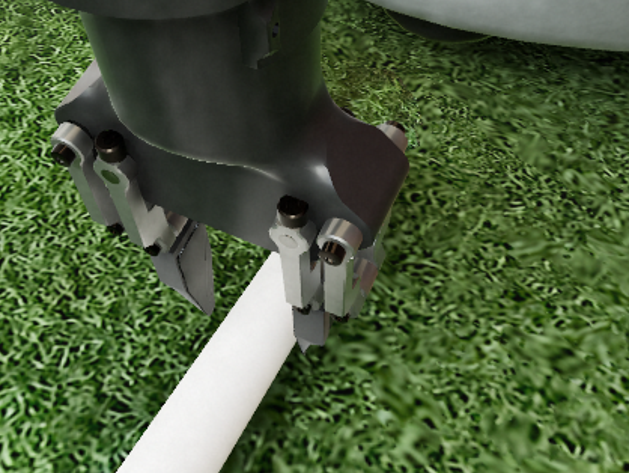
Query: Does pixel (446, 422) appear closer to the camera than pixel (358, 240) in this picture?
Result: nope
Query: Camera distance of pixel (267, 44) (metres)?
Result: approximately 0.133 metres
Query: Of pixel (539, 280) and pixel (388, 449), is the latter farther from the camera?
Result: nope
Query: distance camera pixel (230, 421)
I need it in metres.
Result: approximately 0.252 metres
